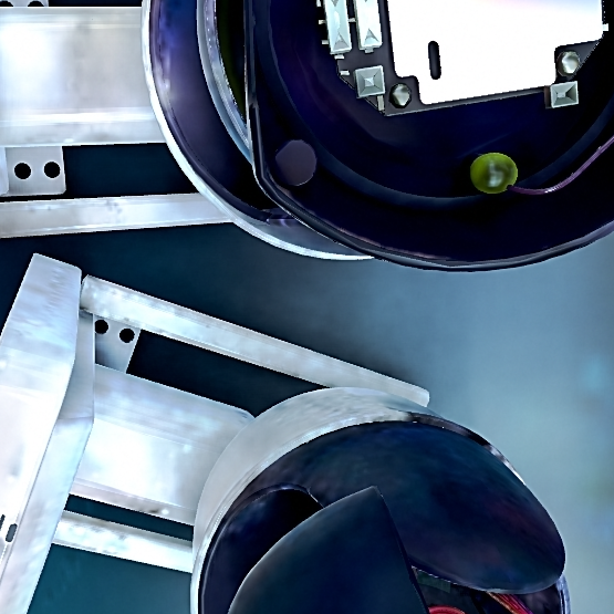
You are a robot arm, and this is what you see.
[request] If I'm looking through this camera, how far away is the white base housing seen at (0,84)?
[reply] Approx. 27.5 centimeters.
[request] Find the distance between pixel (571,60) and the camera.
[reply] Approx. 16.4 centimeters.
[request] Give me the depth of pixel (231,245).
[reply] Approx. 35.4 centimeters.
[request] If you stretched a string from pixel (267,446) straight to the white base housing seen at (0,84), how long would it be?
[reply] Approx. 14.3 centimeters.
[request] how far between pixel (479,158) and pixel (186,469)
[reply] Approx. 18.0 centimeters.
[request] Pixel (99,163) is less than 20 centimeters from camera, true?
[reply] Nope.
[request] Give me the depth of pixel (267,446).
[reply] Approx. 27.0 centimeters.
